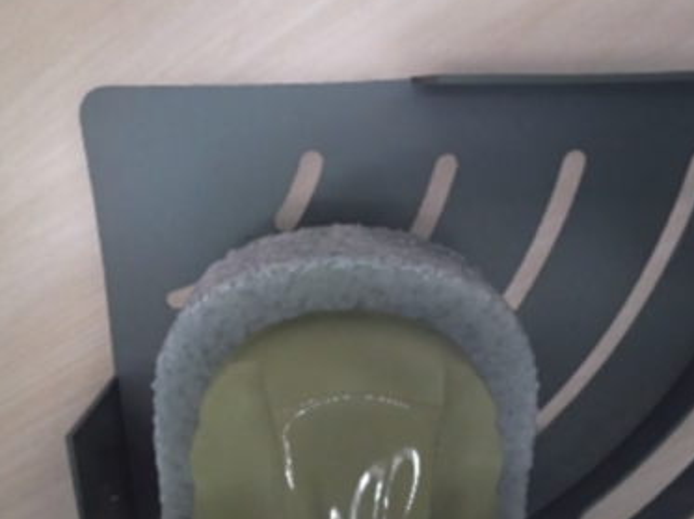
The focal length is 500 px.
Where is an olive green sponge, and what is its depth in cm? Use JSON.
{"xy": [337, 518], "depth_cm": 7.5}
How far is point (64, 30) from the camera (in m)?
0.15
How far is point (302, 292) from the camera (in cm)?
9.0
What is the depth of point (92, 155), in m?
0.15
